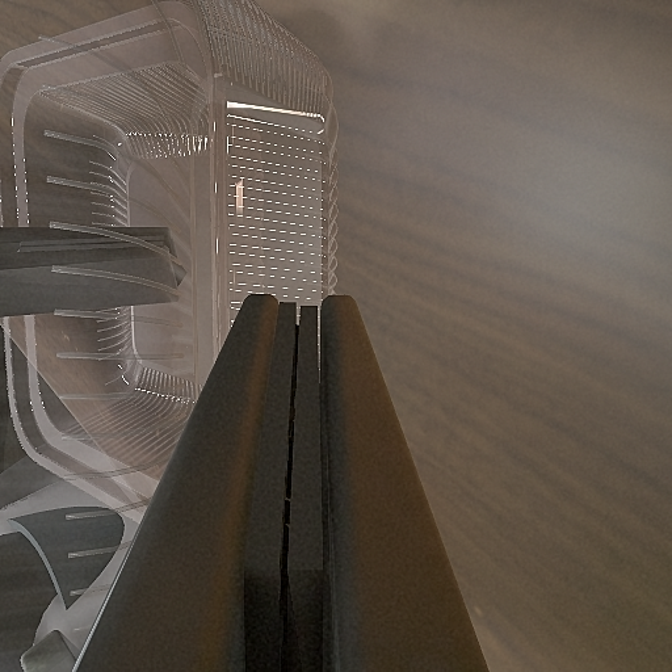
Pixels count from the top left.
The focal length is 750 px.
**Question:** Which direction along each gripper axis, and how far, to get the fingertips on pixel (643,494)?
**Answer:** 7.3 cm to the right, 5.0 cm down, 5.5 cm forward.

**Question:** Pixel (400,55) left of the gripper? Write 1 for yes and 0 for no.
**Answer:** 0

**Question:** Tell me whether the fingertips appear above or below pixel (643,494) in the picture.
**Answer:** Above.

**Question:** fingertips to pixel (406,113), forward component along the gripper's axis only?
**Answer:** Roughly 12.0 cm.

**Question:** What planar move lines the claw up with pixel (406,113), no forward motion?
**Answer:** 2.6 cm to the right, 2.5 cm up.

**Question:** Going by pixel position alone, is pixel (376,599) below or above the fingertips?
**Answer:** Below.

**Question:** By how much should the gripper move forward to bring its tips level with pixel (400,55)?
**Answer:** Roughly 12.5 cm.

